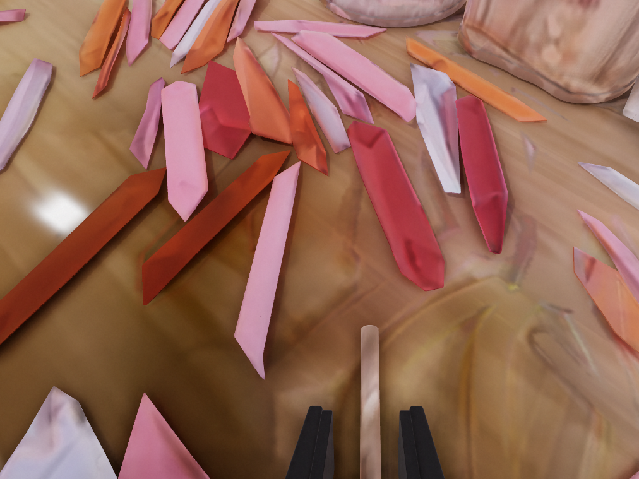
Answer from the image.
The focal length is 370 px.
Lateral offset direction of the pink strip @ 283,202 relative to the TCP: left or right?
left
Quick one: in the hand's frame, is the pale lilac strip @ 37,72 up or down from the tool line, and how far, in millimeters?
up: 130mm
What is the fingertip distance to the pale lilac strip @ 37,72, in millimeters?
275mm
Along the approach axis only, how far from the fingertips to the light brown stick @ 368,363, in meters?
0.022m
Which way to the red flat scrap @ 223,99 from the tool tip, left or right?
left
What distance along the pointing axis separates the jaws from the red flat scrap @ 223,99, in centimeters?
12.7cm
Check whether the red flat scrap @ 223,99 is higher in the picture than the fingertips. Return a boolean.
true
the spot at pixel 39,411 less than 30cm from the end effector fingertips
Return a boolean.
true
